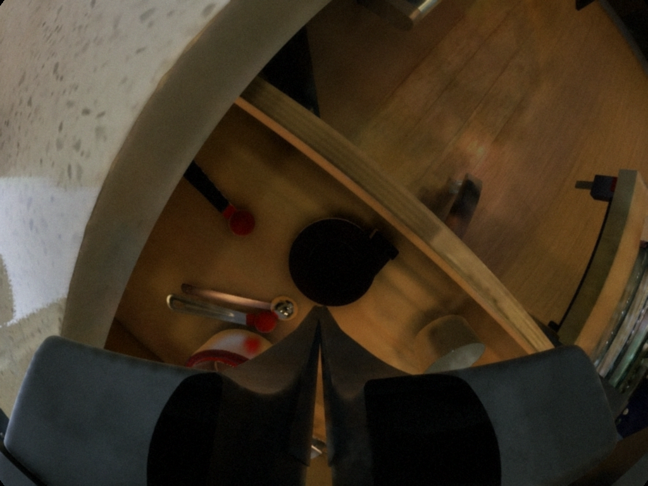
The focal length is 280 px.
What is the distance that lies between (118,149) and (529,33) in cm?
154.8

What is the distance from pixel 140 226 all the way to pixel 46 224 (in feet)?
0.104

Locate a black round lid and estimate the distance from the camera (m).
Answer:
(343, 261), 0.194 m

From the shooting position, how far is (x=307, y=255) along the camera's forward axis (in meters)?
0.191

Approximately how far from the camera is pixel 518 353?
220mm

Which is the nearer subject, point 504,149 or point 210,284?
point 210,284

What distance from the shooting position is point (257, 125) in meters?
0.186

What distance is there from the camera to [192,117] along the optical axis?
0.062 meters

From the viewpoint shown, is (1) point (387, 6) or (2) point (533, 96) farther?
(2) point (533, 96)

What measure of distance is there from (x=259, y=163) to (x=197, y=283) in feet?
0.363

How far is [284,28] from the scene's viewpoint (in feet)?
0.208

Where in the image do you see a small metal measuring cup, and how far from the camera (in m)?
[434,354], 0.170 m

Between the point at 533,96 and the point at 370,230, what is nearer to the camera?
the point at 370,230

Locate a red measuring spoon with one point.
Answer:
(266, 324)

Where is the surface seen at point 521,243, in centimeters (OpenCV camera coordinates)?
(83.1, 0.4, 95.8)

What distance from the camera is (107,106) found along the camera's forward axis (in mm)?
44

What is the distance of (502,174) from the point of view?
90.7 centimetres

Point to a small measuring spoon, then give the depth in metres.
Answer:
(286, 309), 0.205 metres

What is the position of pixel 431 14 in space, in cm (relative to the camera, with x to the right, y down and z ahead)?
(15.7, -33.3, 28.4)

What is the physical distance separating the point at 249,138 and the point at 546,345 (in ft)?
0.809

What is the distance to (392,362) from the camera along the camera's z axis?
0.728 ft

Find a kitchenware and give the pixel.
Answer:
(248, 347)
